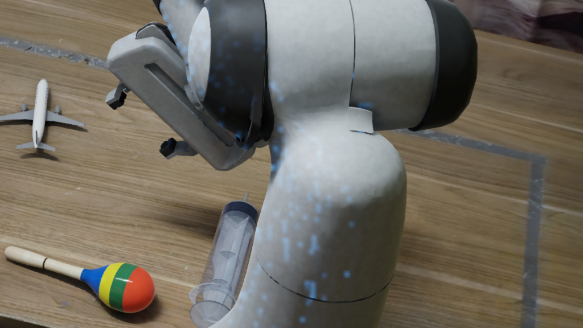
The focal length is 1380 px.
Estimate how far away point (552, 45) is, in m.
2.153
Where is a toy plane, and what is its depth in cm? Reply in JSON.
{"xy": [41, 115], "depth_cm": 183.1}
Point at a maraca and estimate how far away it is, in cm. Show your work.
Pixel: (106, 283)
Endpoints: (4, 251), (154, 296)
Span in pixels = √((154 - 4)² + (296 - 251)²) = 157 px
True span ≈ 19.8 cm
Distance from the camera = focal length · true span / span in pixels = 1380 · 19.8 / 157 = 174.0 cm
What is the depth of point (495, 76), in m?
2.069
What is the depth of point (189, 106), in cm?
156.0
